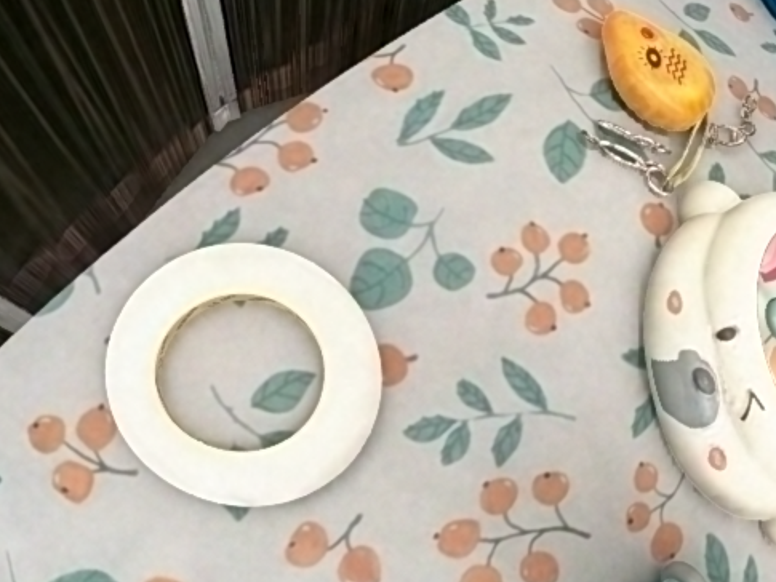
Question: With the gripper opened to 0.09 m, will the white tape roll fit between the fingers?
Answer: no

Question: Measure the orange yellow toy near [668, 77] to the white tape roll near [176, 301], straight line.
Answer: 0.318 m

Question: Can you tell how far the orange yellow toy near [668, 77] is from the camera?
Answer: 0.312 m

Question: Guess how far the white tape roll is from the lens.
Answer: 0.288 m

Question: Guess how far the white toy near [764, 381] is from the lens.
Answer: 0.258 m

